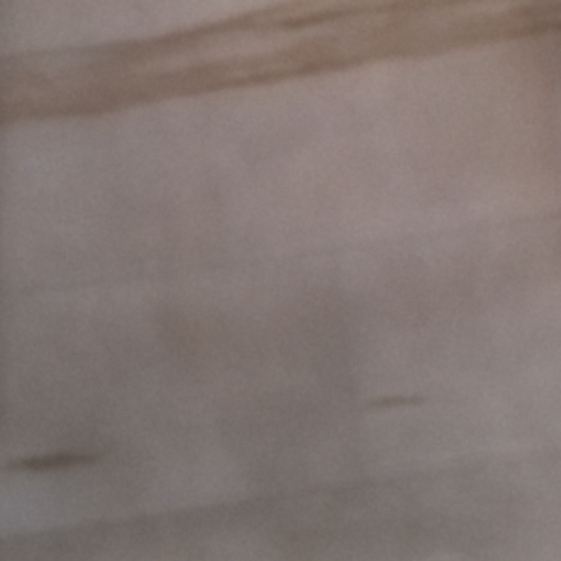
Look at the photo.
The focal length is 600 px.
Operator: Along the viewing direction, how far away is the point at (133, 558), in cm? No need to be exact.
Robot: 12 centimeters.
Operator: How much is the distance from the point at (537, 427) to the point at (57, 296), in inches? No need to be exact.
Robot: 4 inches.
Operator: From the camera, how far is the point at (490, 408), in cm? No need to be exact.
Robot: 12 centimeters.
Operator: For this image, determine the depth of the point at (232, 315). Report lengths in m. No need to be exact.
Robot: 0.11 meters.
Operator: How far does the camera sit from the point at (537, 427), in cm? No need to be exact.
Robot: 13 centimeters.
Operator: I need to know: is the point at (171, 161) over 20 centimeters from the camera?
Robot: Nope.
